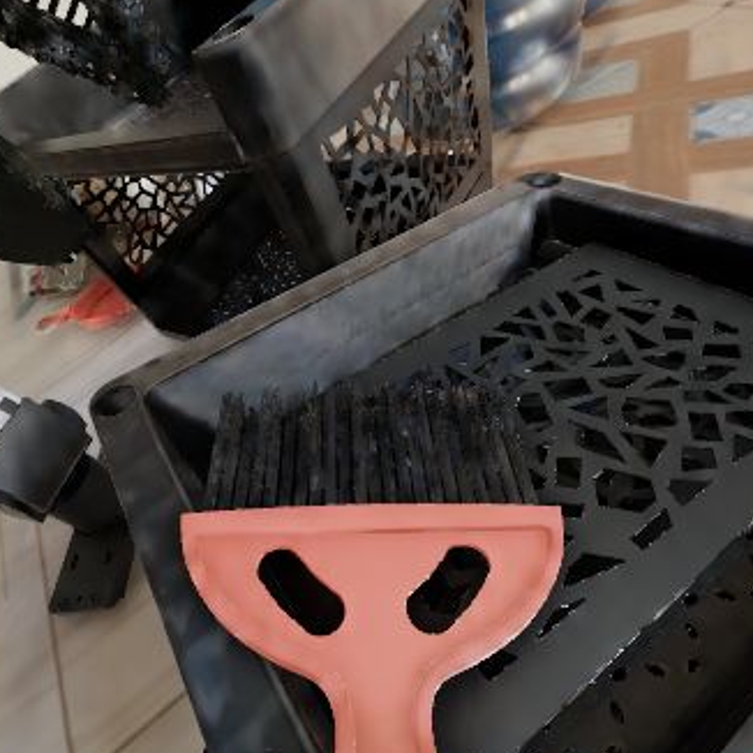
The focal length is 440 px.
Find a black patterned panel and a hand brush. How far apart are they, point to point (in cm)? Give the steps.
Black patterned panel: pixel (463, 707), depth ≈ 13.5 cm
Hand brush: pixel (396, 541), depth ≈ 15.6 cm
Offset across the image ≈ 4.8 cm
Depth offset = 15.6 - 13.5 = 2.1 cm
Total distance = √(offset across the image² + depth offset²) = √(4.8² + 2.1²) = 5.2 cm
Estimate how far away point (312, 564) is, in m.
0.15
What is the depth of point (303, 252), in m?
0.28
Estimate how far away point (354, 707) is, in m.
0.12
